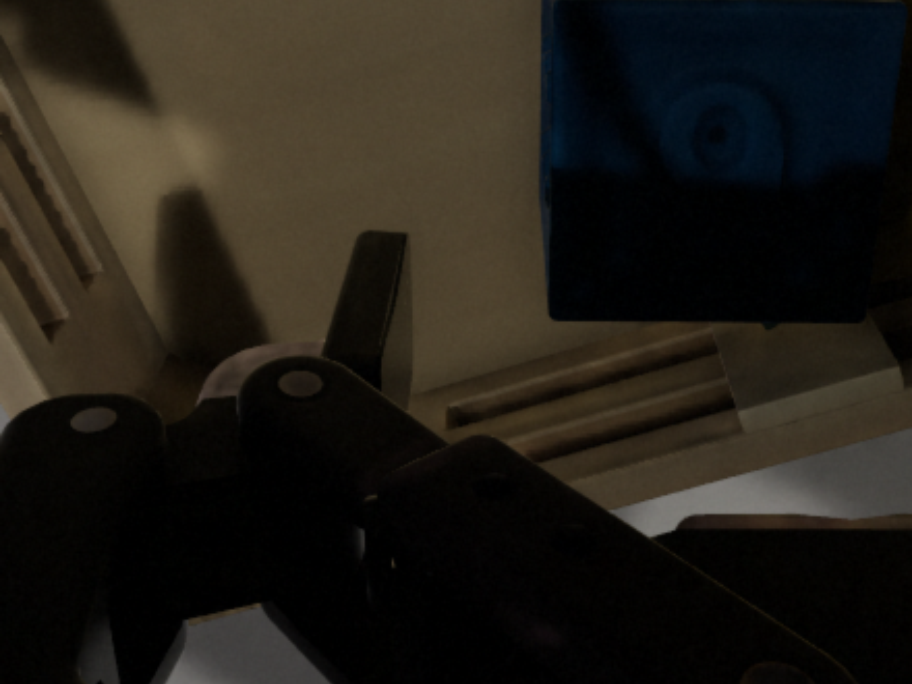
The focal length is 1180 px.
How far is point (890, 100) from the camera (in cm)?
18.3
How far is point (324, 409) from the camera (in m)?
0.111
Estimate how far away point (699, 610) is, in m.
0.081
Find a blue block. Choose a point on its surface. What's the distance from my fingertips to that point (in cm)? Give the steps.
Where the fingertips would meet: pixel (714, 252), depth: about 17.4 cm
Blue block: pixel (678, 115), depth: about 18.3 cm
Ahead = object depth - fingertip depth = 18.3 - 17.4 = 0.9 cm
Right of the fingertips: about -0.4 cm
Down from the fingertips: about -2.1 cm
Distance = sqrt(ahead^2 + right^2 + down^2) = sqrt(0.9^2 + (-0.4)^2 + (-2.1)^2) = 2.3 cm
